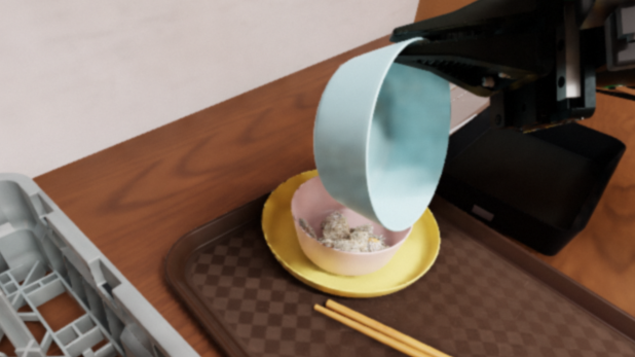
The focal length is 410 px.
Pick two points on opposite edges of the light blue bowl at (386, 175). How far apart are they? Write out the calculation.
True size ≈ 9.9 cm
Edge pixels: (367, 218), (396, 43)
Size in pixels = √((396 − 367)² + (218 − 43)²) = 177 px
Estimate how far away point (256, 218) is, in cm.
45.0
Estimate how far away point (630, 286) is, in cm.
43.0
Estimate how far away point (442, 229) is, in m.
0.464
